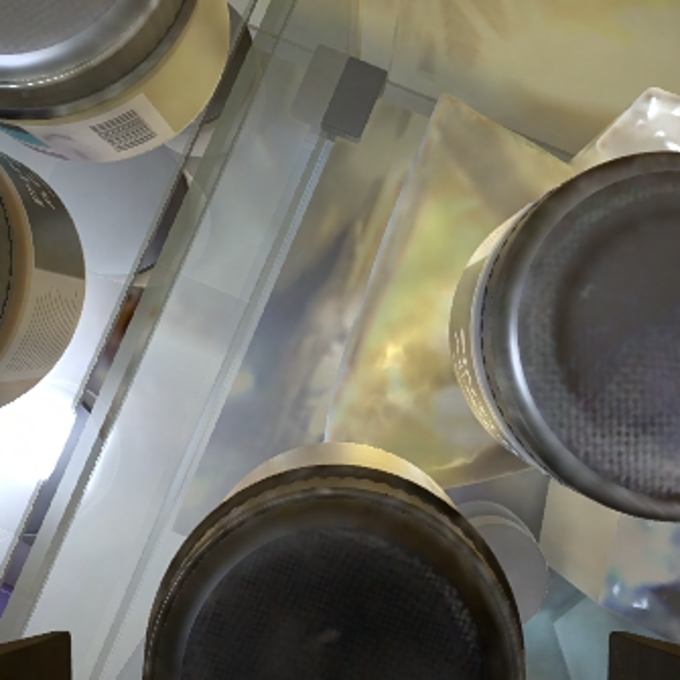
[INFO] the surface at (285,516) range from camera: 17.9 cm
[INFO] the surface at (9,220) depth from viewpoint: 19.2 cm
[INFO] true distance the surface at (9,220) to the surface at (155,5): 5.1 cm
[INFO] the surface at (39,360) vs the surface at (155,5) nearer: The surface at (155,5)
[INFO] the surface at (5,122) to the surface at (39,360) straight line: 5.6 cm
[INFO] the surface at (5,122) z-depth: 20.4 cm
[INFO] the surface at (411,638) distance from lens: 17.8 cm
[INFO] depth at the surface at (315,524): 17.9 cm
